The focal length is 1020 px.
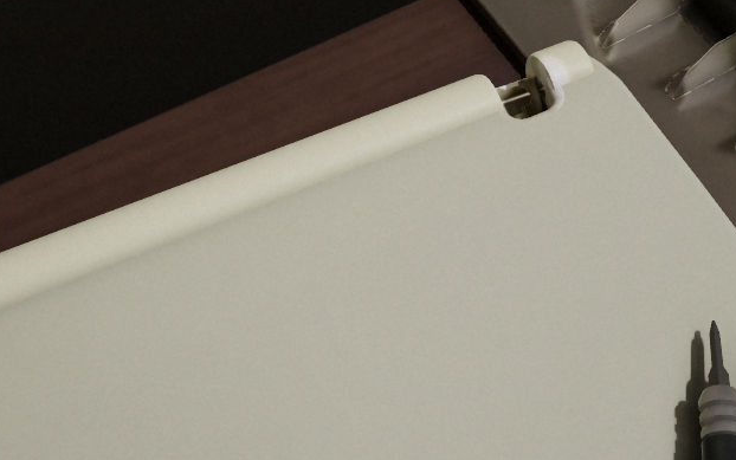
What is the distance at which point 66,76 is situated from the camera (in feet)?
0.90

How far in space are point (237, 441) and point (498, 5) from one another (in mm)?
161

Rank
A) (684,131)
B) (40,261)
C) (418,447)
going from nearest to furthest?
(418,447) < (40,261) < (684,131)

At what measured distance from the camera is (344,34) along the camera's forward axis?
295 millimetres

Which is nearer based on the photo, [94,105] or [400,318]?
[400,318]

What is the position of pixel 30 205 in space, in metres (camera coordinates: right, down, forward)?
(-0.089, -0.007, 0.269)

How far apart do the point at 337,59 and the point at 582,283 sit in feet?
0.39

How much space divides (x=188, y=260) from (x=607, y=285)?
8.6 cm

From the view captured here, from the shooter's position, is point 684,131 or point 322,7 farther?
point 322,7

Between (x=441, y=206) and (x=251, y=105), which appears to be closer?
(x=441, y=206)

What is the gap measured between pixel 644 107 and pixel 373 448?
0.439ft

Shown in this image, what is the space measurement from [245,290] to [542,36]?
0.422ft

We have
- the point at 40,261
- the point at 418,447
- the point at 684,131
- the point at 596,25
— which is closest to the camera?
the point at 418,447

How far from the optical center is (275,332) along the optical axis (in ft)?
0.66

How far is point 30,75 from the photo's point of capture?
26.7 centimetres

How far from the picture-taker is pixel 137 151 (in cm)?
27.7

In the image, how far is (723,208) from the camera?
0.25 meters

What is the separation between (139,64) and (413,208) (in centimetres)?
10.9

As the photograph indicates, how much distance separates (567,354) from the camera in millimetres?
195

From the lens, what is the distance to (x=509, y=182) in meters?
0.22

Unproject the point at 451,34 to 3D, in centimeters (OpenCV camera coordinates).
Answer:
(2.4, -5.6, 29.3)

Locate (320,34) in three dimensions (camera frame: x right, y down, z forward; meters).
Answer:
(-0.015, -0.060, 0.314)

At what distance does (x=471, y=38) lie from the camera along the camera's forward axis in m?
0.29
